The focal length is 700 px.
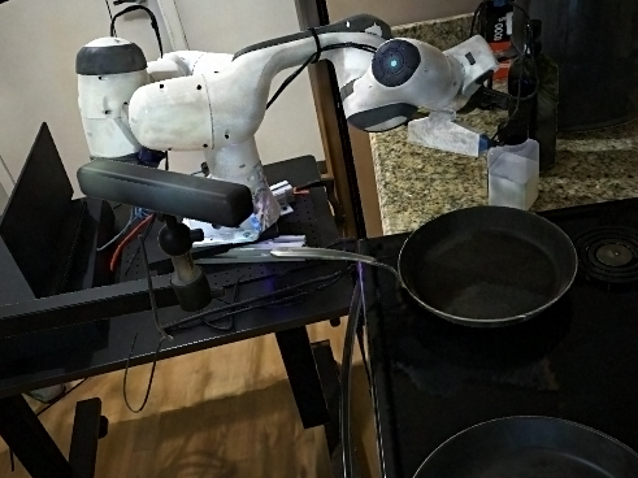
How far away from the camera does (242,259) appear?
5.024 feet

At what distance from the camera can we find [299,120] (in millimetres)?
3101

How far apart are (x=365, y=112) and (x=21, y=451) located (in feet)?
4.704

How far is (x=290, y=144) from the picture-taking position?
10.426ft

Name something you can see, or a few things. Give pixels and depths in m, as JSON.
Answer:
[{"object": "oven door handle", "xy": [355, 317], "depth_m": 1.242}, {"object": "black frying pan", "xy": [535, 255], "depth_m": 1.150}]

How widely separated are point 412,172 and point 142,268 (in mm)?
642

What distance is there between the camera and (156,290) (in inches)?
25.64

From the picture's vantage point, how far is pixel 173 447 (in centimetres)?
221.1

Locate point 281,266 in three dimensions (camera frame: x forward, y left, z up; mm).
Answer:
(1508, 81, -60)

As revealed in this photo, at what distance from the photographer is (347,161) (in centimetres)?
218.0

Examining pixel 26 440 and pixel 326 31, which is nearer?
pixel 326 31

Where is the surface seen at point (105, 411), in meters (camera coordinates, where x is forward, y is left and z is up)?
(2.380, 0.721, -0.583)

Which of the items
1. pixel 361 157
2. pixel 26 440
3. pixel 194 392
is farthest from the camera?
pixel 194 392

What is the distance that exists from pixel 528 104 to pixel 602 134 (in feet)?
0.885

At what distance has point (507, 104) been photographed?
46.39 inches

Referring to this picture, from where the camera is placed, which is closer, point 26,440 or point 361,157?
point 26,440

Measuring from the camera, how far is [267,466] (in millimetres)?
2094

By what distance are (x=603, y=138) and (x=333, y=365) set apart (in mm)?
1088
